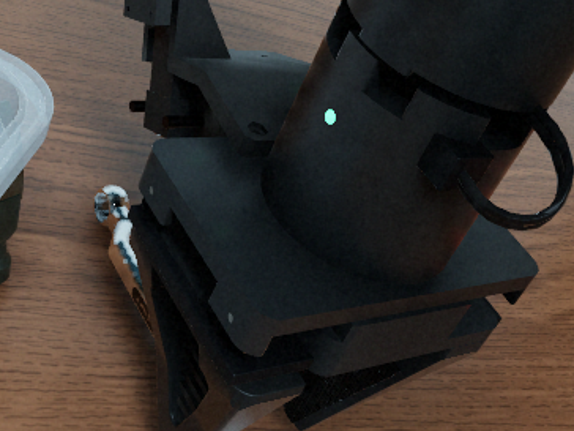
**Question:** distance from camera to the surface at (x=492, y=73), in centimetres?
**Answer:** Somewhere near 20.7 cm.

**Question:** How far into the scene is the surface at (x=283, y=19), counting from the camera, in centimetres?
**Answer:** 57.6 cm.

**Question:** Distance of the surface at (x=229, y=359) from camera < 10 cm? Reply YES or NO.
**Answer:** NO

**Question:** Determine whether the surface at (x=429, y=362) is positioned farther from the camera than the surface at (x=253, y=308). Reply YES or NO.
**Answer:** YES

